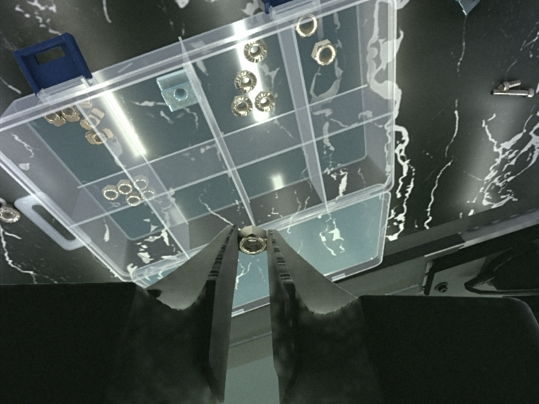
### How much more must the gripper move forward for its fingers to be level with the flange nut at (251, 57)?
9.9 cm

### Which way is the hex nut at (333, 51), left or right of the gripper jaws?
right

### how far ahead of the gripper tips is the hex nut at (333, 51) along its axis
10.9 cm

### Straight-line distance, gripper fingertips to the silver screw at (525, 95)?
24.7 cm

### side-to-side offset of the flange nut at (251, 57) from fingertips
0.2 cm to the left

